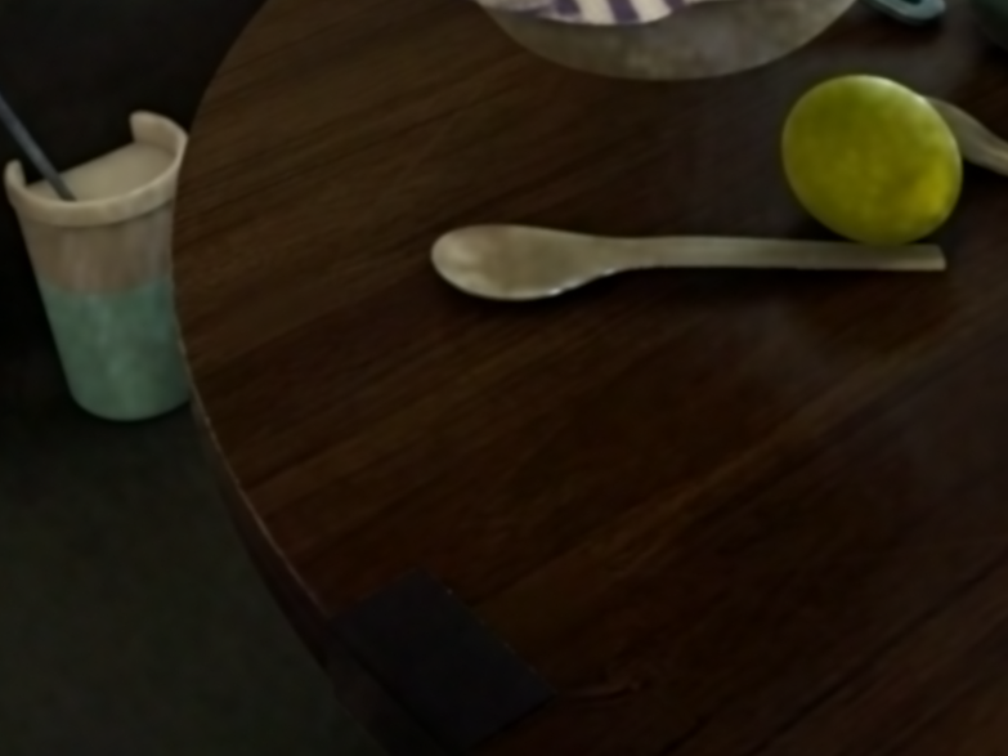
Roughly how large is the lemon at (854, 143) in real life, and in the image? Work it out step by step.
Actual size ≈ 5.6 cm
Opposite edges: (805, 94), (937, 226)
Apparent size = √((937 − 805)² + (226 − 94)²) = 187 px
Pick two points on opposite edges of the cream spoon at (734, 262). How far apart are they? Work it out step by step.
Actual size ≈ 14.7 cm
Opposite edges: (433, 262), (944, 262)
Apparent size = 944 − 433 = 511 px
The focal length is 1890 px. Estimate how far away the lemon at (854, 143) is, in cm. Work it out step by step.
Depth = focal length × actual size / apparent size = 1890 × 5.6 / 187 = 56.6 cm
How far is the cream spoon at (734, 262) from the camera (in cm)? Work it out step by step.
Depth = focal length × actual size / apparent size = 1890 × 14.7 / 511 = 54.4 cm
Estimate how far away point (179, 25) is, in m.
1.67
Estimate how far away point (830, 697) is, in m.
0.42
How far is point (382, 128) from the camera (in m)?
0.65
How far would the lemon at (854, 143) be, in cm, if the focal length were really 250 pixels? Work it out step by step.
Depth = focal length × actual size / apparent size = 250 × 5.6 / 187 = 7.5 cm
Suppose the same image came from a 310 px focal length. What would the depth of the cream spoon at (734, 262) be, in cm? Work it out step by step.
Depth = focal length × actual size / apparent size = 310 × 14.7 / 511 = 8.9 cm
